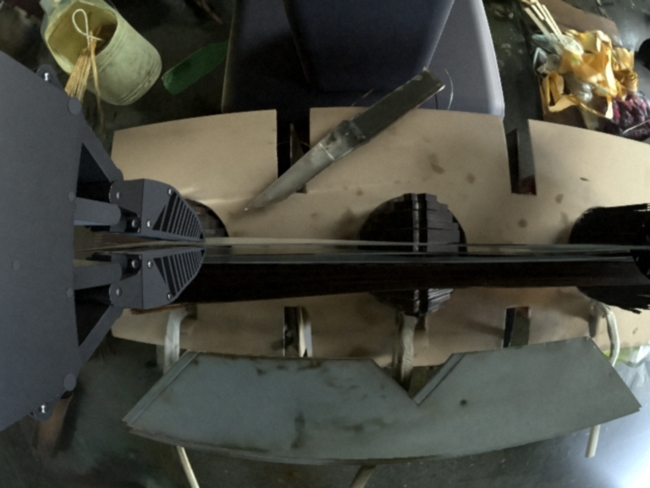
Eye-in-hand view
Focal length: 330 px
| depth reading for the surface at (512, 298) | 25.4 cm |
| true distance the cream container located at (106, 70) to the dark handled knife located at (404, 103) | 72.6 cm |
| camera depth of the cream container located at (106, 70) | 58.6 cm |
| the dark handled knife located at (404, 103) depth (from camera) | 25.3 cm |
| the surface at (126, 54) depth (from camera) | 60.2 cm |
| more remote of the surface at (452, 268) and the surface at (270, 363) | the surface at (270, 363) |
